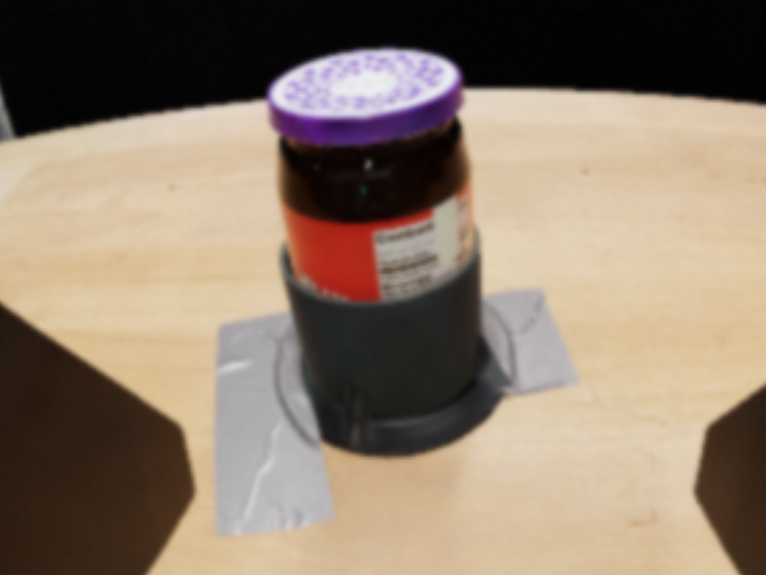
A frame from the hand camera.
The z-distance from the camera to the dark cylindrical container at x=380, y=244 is 21 cm.
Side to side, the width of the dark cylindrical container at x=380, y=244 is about 7 cm.
